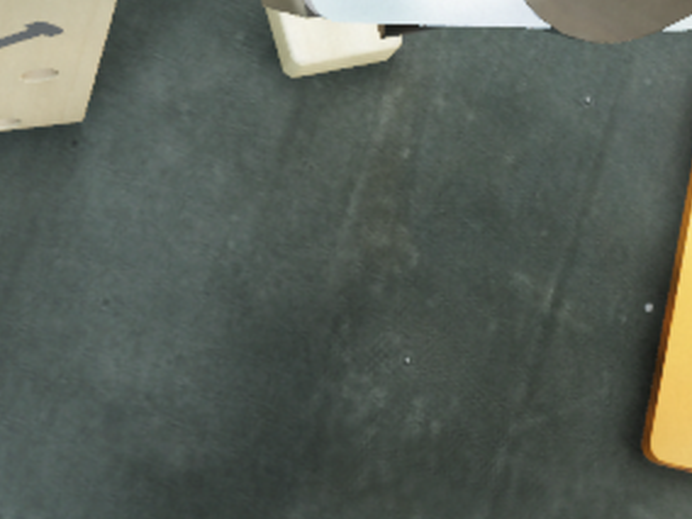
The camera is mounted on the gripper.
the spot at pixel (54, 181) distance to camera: 14 in
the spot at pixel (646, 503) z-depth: 14 in
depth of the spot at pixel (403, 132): 15 in
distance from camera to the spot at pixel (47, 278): 13 in
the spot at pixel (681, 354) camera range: 15 in
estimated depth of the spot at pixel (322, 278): 14 in
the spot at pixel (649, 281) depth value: 15 in
